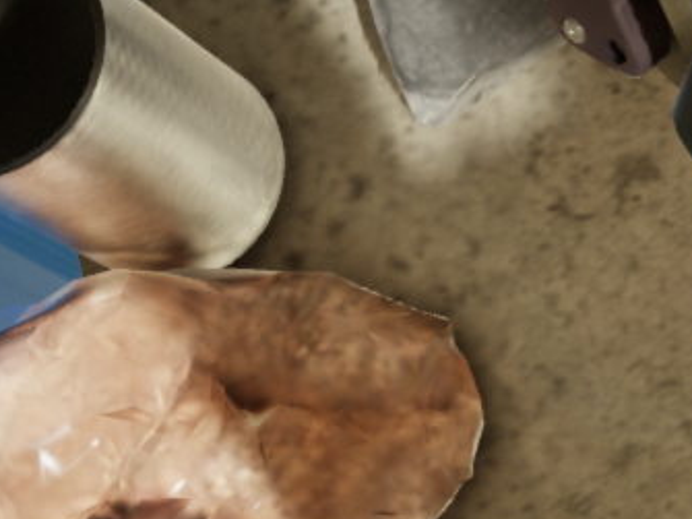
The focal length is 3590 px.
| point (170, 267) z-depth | 1.183 m |
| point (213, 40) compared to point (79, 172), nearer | point (79, 172) |
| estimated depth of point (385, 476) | 1.145 m |
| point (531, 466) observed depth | 1.167 m |
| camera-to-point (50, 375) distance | 1.112 m |
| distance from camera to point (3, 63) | 1.143 m |
